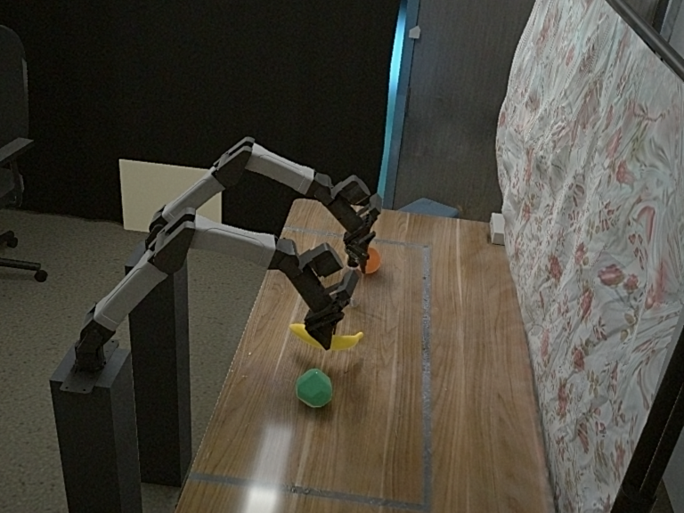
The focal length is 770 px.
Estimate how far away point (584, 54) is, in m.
1.657
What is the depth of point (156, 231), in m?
2.130
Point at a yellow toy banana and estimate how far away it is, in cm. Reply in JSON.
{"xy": [335, 345], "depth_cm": 180.5}
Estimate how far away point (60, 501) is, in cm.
251.3
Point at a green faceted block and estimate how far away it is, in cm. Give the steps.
Location: (315, 388)
Opposite edges: (303, 375), (326, 403)
Apparent span = sqrt((326 - 303)**2 + (403 - 375)**2) = 36 px
Real span ~ 8.0 cm
Depth = focal length * real span / apparent span = 770 * 8.0 / 36 = 171.1 cm
